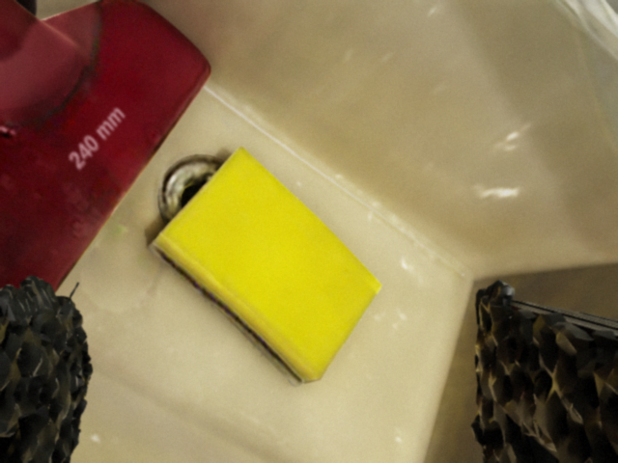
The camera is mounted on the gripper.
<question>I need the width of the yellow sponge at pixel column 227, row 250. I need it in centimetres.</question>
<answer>7.9 cm</answer>
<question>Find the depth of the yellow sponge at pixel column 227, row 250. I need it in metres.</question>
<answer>0.394 m</answer>
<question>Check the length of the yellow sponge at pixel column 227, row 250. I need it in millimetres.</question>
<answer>118 mm</answer>
